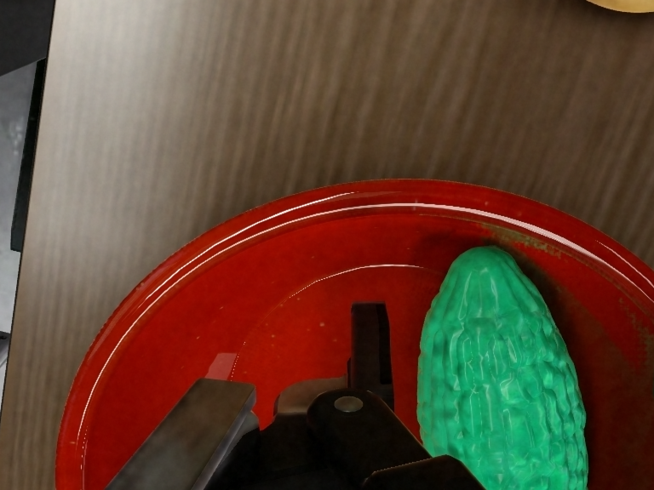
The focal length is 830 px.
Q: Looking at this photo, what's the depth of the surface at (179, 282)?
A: 17.6 cm
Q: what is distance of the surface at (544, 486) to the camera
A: 20.2 cm
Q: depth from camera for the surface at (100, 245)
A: 23.1 cm
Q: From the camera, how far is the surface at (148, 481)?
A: 9.8 cm
